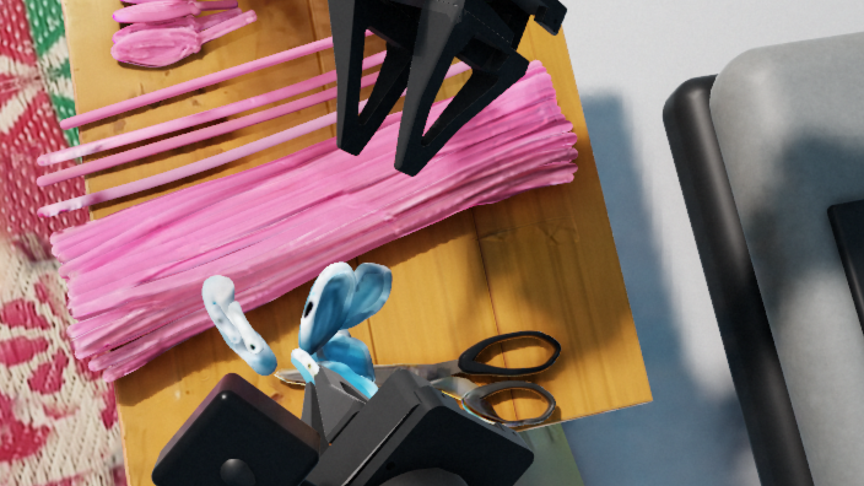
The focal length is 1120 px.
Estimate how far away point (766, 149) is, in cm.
81.2
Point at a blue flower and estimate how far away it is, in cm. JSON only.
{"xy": [328, 336], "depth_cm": 53.7}
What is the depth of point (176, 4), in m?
0.664
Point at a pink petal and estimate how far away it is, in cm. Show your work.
Position in the image: (158, 10)
Opposite edges: (113, 15), (238, 3)
Apparent span = √((238 - 113)² + (15 - 3)²) = 126 px
Actual span ≈ 7.2 cm
Depth = focal length · actual span / apparent span = 1120 · 7.2 / 126 = 64.0 cm
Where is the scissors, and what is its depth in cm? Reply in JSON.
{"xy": [432, 372], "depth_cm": 64.0}
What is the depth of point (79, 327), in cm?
57.1
